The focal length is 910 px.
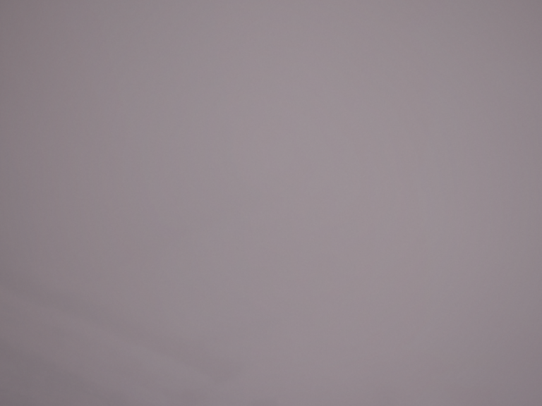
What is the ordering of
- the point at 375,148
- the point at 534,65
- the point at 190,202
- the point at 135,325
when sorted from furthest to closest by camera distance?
the point at 135,325, the point at 190,202, the point at 375,148, the point at 534,65

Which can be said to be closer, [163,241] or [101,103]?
[101,103]

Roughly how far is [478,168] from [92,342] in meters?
0.24

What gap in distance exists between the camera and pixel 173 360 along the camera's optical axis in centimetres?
52.5

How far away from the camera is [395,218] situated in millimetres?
455

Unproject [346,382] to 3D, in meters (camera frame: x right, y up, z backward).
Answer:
(0.043, -0.102, -0.516)

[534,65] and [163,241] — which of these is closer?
[534,65]

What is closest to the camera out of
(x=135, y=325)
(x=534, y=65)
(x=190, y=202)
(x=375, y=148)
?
(x=534, y=65)

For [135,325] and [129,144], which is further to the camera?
[135,325]

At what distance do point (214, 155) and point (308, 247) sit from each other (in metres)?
0.07

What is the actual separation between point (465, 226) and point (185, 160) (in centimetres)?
14.3

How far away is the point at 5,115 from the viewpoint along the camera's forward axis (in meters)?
0.45

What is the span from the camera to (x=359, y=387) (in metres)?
0.52

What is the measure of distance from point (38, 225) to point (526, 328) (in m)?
0.27

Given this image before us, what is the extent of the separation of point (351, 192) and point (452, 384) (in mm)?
135

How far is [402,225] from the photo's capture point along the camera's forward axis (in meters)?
0.46

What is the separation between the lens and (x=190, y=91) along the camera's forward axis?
0.43 metres

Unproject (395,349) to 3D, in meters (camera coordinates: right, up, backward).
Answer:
(0.068, -0.081, -0.499)

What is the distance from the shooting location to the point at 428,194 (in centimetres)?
44.5

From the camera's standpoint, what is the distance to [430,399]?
1.689 ft

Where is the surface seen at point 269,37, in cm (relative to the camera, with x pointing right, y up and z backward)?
(-0.1, 7.5, -41.4)

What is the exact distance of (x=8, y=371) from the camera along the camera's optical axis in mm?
547
